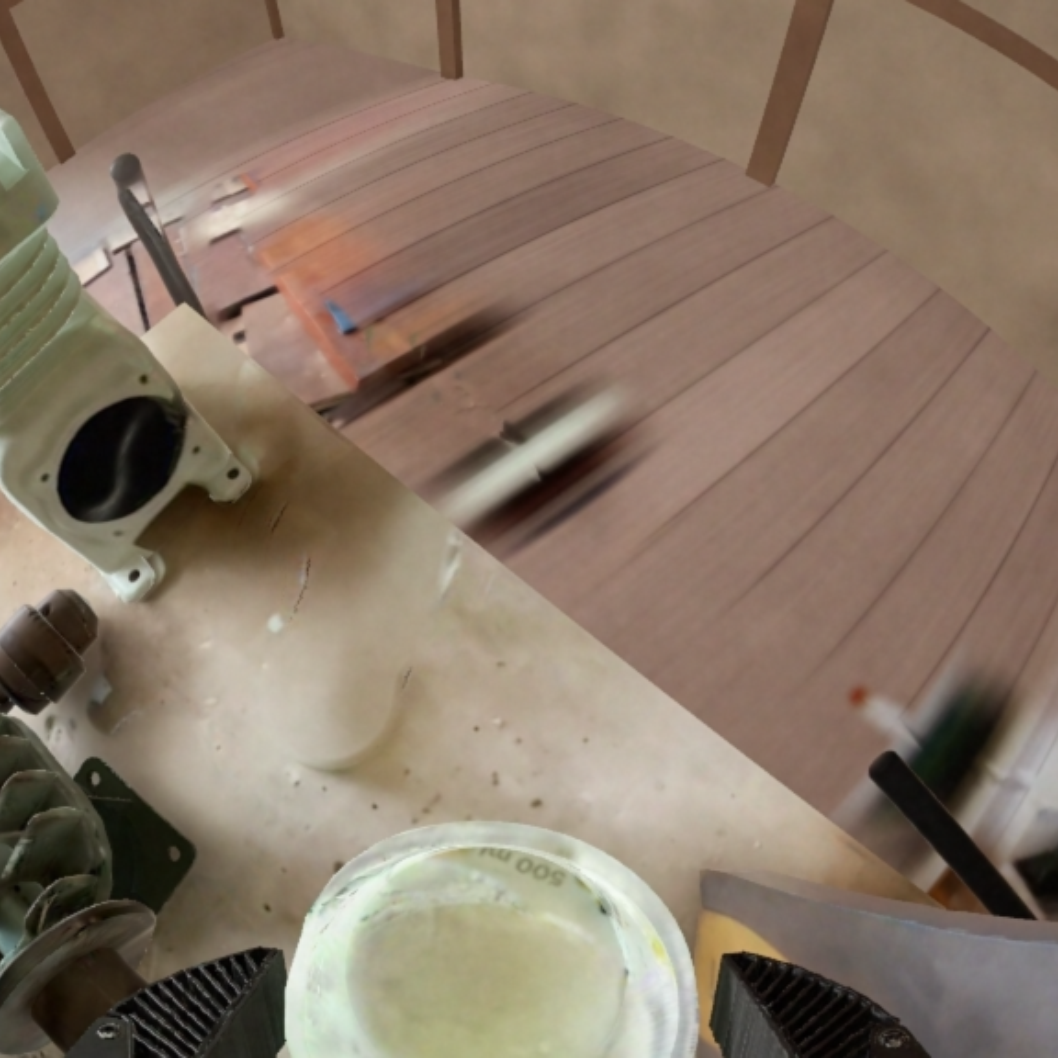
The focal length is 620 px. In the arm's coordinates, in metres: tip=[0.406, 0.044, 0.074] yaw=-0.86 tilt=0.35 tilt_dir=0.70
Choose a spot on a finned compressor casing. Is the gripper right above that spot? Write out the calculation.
Finned compressor casing: pixel (0, 337)
Spot straight below the gripper: (502, 948)
Error right in the image ~ -0.212 m
Error up in the image ~ 0.200 m
Image right, in the arm's axes = (cos(yaw), sin(yaw)) = (cos(-0.86), sin(-0.86)) = (0.652, -0.758)
Image up, in the arm's axes = (-sin(yaw), cos(yaw)) = (0.758, 0.652)
Move = error right * image right + error up * image up = -0.212 * (0.652, -0.758) + 0.200 * (0.758, 0.652) = (0.013, 0.291) m
New position = tip + move = (0.406, 0.044) + (0.013, 0.291) = (0.419, 0.335) m
Length of the move = sqrt(0.013**2 + 0.291**2) = 0.291 m
Lined up (within 0.02 m)? 0.291 >= 0.02, so no
